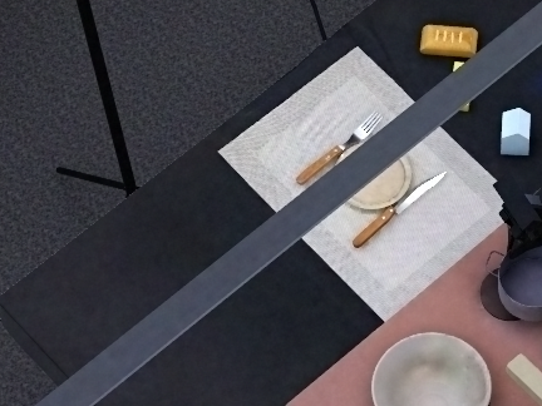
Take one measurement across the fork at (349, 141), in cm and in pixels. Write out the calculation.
Physical size: about 18.5 cm
Edge pixels: (298, 184), (379, 116)
Size in the image = sqrt((379 - 298)^2 + (184 - 116)^2) = 106 px
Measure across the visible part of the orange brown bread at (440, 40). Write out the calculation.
Physical size: about 9.5 cm
Edge pixels: (421, 39), (476, 43)
Size in the image = sqrt((476 - 421)^2 + (43 - 39)^2) = 55 px
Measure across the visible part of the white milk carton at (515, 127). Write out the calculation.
Physical size: about 8.5 cm
Edge pixels: (514, 155), (516, 107)
Size in the image = sqrt((516 - 514)^2 + (155 - 107)^2) = 48 px
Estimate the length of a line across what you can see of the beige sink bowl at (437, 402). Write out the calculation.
Physical size: about 18.7 cm
Edge pixels: (371, 387), (491, 387)
Size in the image = 491 - 371 = 120 px
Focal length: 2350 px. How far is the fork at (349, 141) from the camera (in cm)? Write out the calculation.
Distance = focal length * physical size / size in the image = 2350 * 18.5 / 106 = 410.1 cm
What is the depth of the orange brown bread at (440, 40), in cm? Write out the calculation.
Distance = focal length * physical size / size in the image = 2350 * 9.5 / 55 = 405.9 cm
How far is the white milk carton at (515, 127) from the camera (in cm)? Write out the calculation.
Distance = focal length * physical size / size in the image = 2350 * 8.5 / 48 = 416.1 cm
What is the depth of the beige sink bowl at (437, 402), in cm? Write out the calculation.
Distance = focal length * physical size / size in the image = 2350 * 18.7 / 120 = 366.2 cm
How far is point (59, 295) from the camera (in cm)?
383.6
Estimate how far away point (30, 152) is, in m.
4.924
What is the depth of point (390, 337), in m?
3.739
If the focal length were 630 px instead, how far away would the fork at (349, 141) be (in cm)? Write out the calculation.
Distance = focal length * physical size / size in the image = 630 * 18.5 / 106 = 110.0 cm
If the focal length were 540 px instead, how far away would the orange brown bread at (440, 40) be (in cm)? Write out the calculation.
Distance = focal length * physical size / size in the image = 540 * 9.5 / 55 = 93.3 cm
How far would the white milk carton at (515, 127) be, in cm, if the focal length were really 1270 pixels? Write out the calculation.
Distance = focal length * physical size / size in the image = 1270 * 8.5 / 48 = 224.9 cm
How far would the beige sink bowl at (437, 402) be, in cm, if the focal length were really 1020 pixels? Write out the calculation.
Distance = focal length * physical size / size in the image = 1020 * 18.7 / 120 = 158.9 cm
